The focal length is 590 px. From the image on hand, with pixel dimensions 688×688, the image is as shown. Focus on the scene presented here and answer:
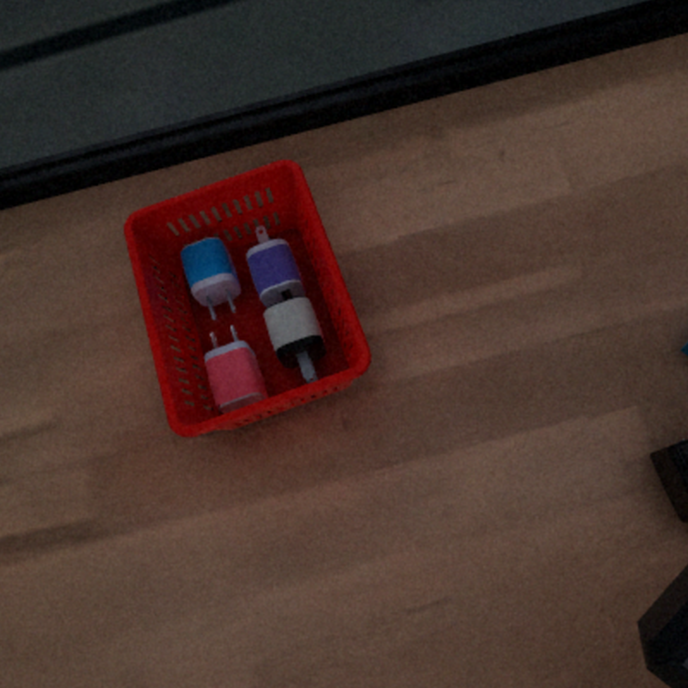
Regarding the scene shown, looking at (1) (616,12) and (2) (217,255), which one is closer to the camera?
(2) (217,255)

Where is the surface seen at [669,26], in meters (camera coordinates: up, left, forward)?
(0.224, -0.229, 0.412)

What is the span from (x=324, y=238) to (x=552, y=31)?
0.762 ft

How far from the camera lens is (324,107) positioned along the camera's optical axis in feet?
1.342

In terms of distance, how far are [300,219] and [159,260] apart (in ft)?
0.298

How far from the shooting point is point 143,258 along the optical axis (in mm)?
348

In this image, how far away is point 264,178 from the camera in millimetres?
357

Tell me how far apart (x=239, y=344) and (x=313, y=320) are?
0.147 feet

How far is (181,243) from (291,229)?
0.234 ft

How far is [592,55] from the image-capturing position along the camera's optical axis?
1.367ft

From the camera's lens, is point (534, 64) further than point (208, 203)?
Yes

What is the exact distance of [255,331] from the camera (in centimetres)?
37.6

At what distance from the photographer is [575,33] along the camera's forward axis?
40.4 centimetres

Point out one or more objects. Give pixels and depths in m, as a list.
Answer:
- blue charger plug (210, 260): 0.363 m
- white charger plug (300, 344): 0.336 m
- purple charger plug (270, 264): 0.357 m
- pink charger plug (236, 362): 0.339 m

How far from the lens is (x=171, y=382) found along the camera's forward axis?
0.316 m

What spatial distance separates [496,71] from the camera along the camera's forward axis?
417mm

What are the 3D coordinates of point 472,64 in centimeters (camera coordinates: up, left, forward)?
(19.1, -8.7, 40.5)

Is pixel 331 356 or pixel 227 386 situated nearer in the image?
pixel 227 386
